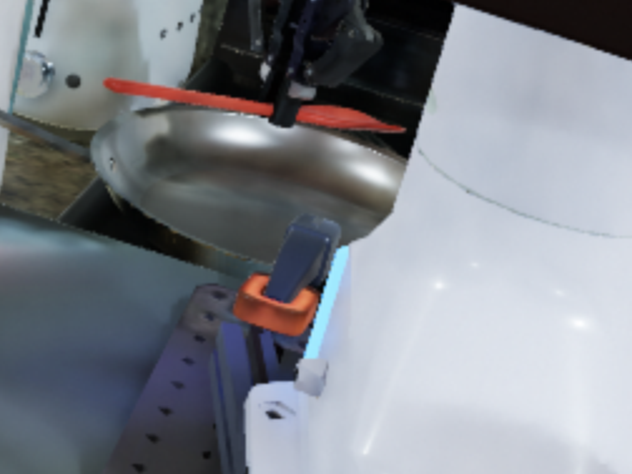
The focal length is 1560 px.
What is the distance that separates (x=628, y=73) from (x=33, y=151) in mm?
961

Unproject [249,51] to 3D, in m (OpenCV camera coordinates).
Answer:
(-0.068, -0.191, 1.602)

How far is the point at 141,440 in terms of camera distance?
0.67 m

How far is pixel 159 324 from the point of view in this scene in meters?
0.80

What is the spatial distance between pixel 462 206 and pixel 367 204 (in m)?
0.73

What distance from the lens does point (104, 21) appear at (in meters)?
1.42

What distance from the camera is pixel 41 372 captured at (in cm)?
72.5

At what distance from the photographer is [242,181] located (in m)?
1.30

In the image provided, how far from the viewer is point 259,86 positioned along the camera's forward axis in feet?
5.19

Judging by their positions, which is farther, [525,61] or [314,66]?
[314,66]

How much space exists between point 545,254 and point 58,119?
93.2 cm

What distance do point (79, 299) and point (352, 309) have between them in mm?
234

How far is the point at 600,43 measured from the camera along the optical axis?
0.43 meters

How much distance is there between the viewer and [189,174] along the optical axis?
1.28m

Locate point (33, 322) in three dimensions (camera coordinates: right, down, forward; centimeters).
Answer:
(-13.8, 4.2, 76.5)

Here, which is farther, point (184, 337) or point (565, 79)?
point (184, 337)

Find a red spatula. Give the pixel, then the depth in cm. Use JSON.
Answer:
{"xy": [144, 91], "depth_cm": 108.2}
